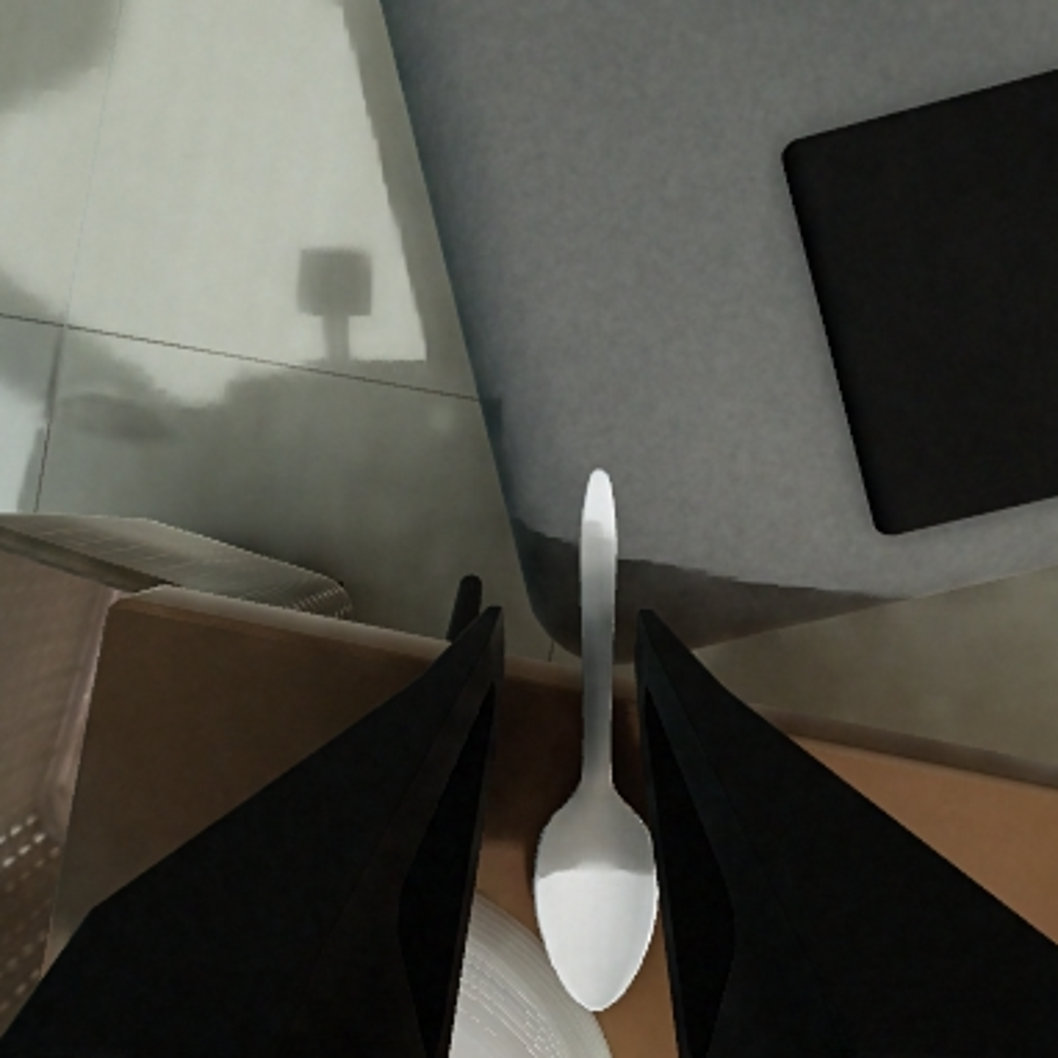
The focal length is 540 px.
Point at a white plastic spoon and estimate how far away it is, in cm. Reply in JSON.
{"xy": [599, 929], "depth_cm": 11.2}
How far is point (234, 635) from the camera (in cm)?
12.1
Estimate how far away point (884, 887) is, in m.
0.04
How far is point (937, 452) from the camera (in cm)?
19.2
